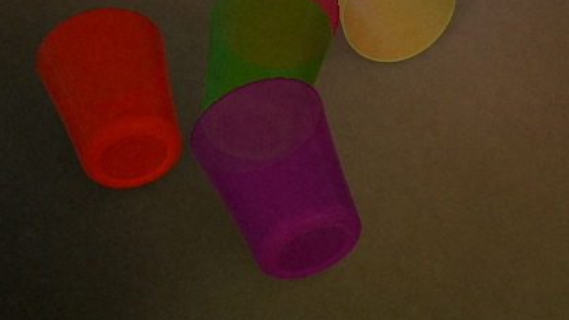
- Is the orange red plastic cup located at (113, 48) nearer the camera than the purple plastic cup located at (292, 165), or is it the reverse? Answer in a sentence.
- Weighing the orange red plastic cup located at (113, 48) against the purple plastic cup located at (292, 165) for camera distance, the nearer is the purple plastic cup.
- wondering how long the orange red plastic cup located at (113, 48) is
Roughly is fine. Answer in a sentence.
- In real life, the orange red plastic cup located at (113, 48) is about 4 inches long.
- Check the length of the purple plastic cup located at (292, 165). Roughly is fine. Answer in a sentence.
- The maximum extent of the purple plastic cup located at (292, 165) is roughly 4 inches.
